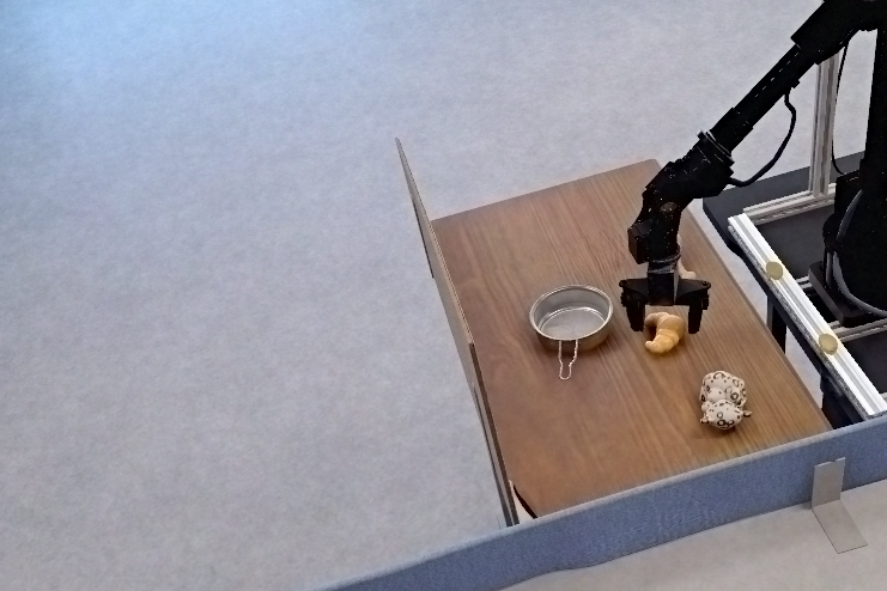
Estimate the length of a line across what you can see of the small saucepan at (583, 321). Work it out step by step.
True size ≈ 9.4 cm
Opposite edges: (542, 344), (612, 307)
Size in the image = sqrt((612 - 542)^2 + (344 - 307)^2) = 79 px
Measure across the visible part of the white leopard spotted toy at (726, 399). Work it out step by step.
True size ≈ 6.5 cm
Opposite edges: (726, 372), (726, 429)
Size in the image = 429 - 372 = 57 px
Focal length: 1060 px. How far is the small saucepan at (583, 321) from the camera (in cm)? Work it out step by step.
Depth = focal length * true size / size in the image = 1060 * 9.4 / 79 = 126.1 cm
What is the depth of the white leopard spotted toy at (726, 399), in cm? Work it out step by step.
Depth = focal length * true size / size in the image = 1060 * 6.5 / 57 = 120.9 cm
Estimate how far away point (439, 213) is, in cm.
273.9
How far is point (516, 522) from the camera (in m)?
1.088
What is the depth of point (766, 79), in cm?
105.0
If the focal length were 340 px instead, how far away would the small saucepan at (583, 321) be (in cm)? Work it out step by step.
Depth = focal length * true size / size in the image = 340 * 9.4 / 79 = 40.5 cm
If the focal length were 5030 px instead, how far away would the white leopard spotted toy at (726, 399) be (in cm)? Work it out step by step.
Depth = focal length * true size / size in the image = 5030 * 6.5 / 57 = 573.6 cm
